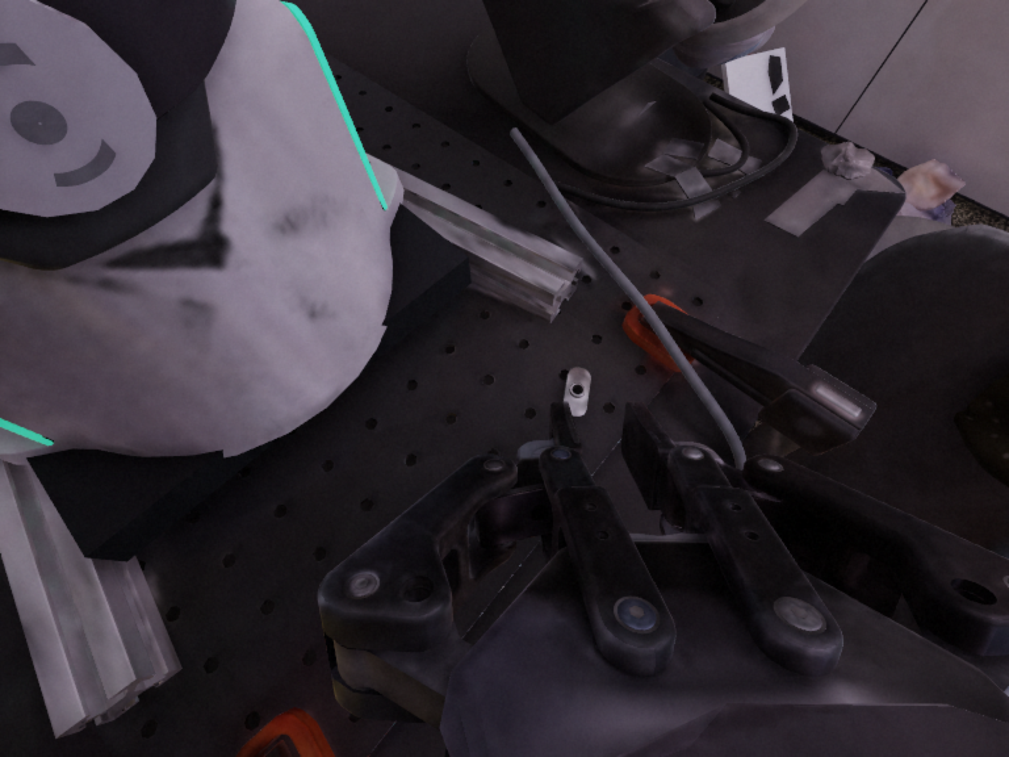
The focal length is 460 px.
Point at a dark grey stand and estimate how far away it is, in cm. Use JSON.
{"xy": [557, 68], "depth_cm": 26.1}
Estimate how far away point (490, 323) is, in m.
0.229
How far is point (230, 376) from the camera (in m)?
0.143
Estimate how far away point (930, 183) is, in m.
1.282
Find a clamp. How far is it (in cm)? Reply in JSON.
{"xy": [819, 418], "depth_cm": 17.4}
